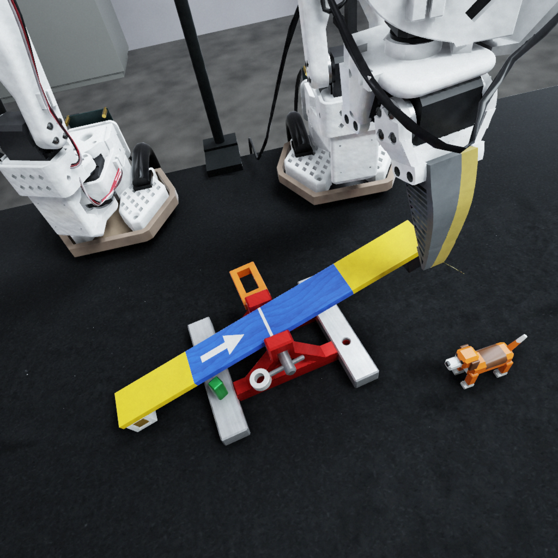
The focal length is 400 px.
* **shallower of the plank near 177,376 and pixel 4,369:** the plank near 177,376
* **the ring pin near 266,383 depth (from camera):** 9.5 in
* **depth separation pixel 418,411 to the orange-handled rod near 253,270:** 1.7 in
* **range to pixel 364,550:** 8.3 in
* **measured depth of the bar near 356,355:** 10.6 in
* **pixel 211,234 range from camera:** 15.2 in
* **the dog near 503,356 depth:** 9.6 in
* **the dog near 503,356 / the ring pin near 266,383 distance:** 5.7 in
